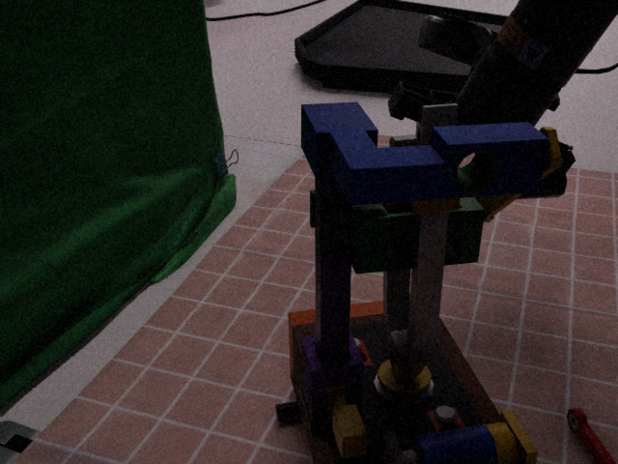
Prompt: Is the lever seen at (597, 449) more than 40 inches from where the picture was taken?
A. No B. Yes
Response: A

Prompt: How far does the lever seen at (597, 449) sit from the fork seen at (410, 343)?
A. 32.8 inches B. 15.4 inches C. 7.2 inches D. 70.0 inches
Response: C

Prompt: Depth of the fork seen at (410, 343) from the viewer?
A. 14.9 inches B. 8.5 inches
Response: A

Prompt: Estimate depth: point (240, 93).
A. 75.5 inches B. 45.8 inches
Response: B

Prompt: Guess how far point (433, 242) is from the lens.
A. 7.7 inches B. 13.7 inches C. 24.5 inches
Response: B

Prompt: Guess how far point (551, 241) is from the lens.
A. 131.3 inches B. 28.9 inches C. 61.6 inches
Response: B

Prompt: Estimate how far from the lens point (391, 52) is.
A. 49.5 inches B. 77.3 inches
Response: A

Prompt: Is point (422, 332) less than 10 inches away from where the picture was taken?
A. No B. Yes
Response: A

